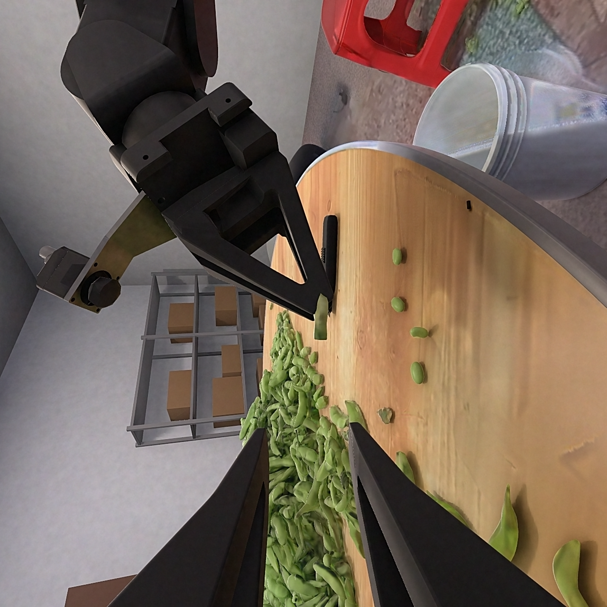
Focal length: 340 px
3D distance between the red plastic stool located at [391, 57] and the green pod located at [321, 325] ... 141.8 centimeters
measured depth of the red plastic stool located at [391, 57] ... 122.5 centimeters
point [561, 107] observed depth ... 69.1 centimeters
depth reading for point [247, 223] ... 18.0 centimeters
deeper of the green pod located at [321, 325] and point [367, 435] ... the green pod located at [321, 325]
point [337, 39] depth estimate ... 118.1 centimeters
